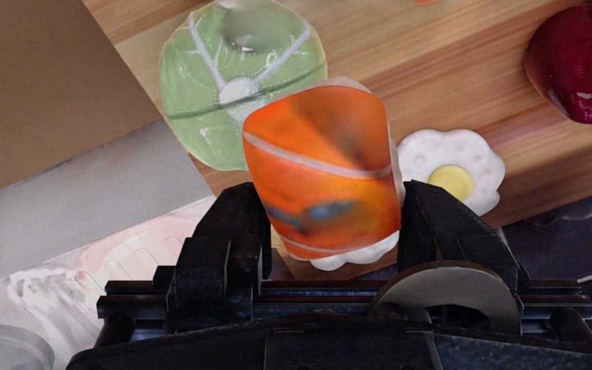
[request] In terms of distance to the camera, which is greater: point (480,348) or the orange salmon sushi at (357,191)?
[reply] The orange salmon sushi at (357,191).
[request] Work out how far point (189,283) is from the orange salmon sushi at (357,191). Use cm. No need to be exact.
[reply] 4 cm.
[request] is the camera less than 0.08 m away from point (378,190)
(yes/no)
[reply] No.
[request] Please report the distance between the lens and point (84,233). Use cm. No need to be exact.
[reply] 35 cm.
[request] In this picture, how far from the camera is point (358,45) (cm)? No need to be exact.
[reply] 28 cm.
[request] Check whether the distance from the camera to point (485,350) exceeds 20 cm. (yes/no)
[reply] No.
